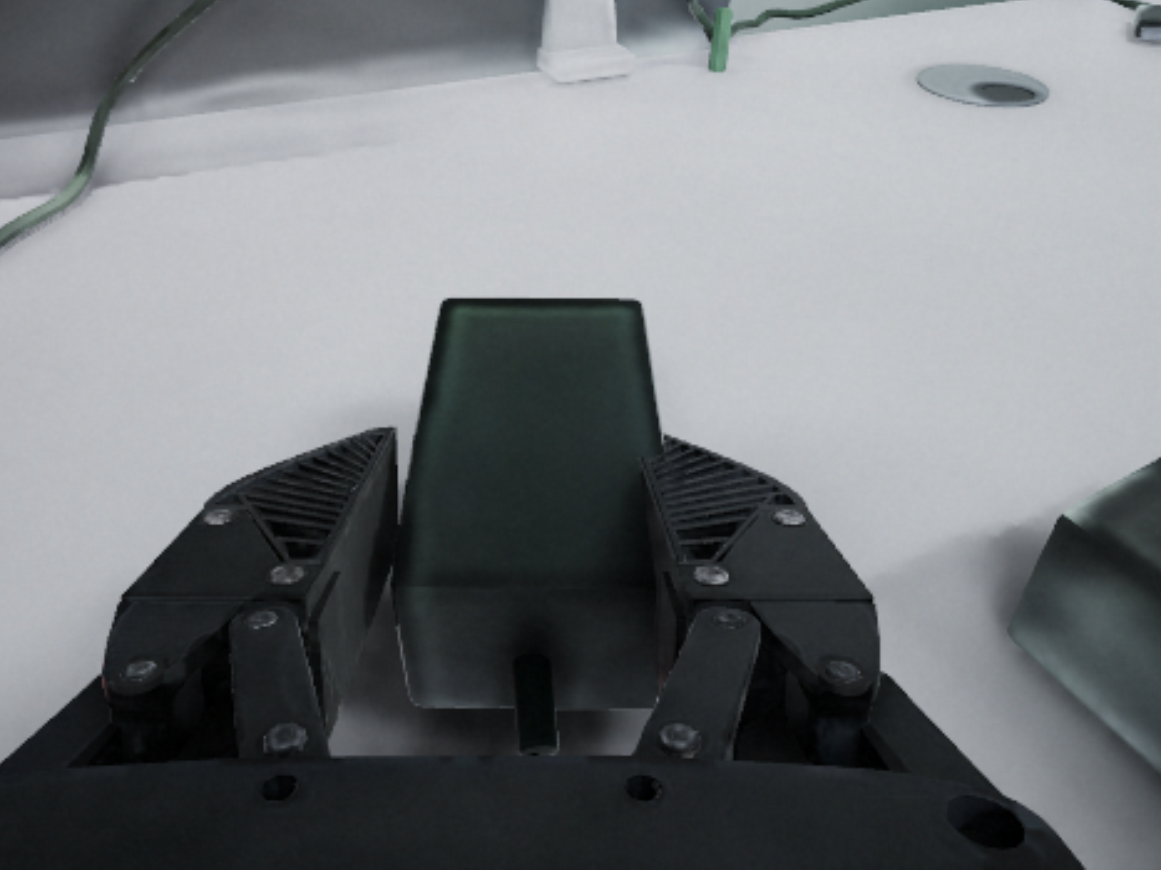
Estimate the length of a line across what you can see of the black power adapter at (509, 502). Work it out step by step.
Actual size ≈ 4.2 cm
Endpoints: (403, 499), (646, 506)
Apparent size = √((646 − 403)² + (506 − 499)²) = 243 px
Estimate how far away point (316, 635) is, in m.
0.11
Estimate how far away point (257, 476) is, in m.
0.15
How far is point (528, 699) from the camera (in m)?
0.14
